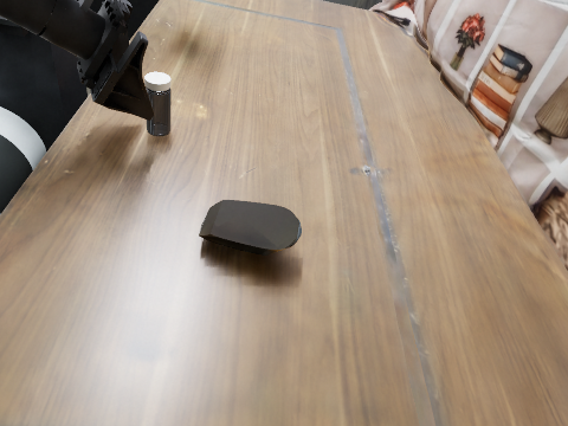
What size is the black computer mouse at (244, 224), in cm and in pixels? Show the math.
Physical size ≈ 11.4 cm
Endpoints: (205, 217), (300, 236)
Apparent size = √((300 − 205)² + (236 − 217)²) = 97 px
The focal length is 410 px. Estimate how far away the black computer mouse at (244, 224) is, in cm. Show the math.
Depth = focal length × physical size / apparent size = 410 × 11.4 / 97 = 48.2 cm
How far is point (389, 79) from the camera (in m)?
0.931
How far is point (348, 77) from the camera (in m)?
0.901
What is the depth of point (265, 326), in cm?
43.3
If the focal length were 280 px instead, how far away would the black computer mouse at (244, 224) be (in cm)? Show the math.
Depth = focal length × physical size / apparent size = 280 × 11.4 / 97 = 32.9 cm
